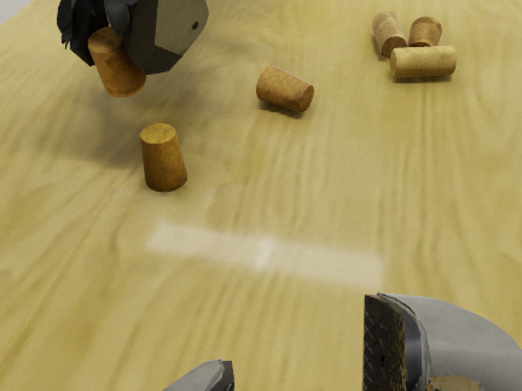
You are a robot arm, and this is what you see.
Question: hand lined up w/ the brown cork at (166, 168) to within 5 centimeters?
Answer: No.

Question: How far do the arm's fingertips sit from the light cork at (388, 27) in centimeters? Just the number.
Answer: 31.4

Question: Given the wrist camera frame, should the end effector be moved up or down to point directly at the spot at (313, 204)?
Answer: up

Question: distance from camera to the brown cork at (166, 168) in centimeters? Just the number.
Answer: 28.3

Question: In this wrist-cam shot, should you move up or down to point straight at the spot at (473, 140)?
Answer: up

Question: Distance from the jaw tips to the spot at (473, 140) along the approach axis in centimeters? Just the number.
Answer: 19.9

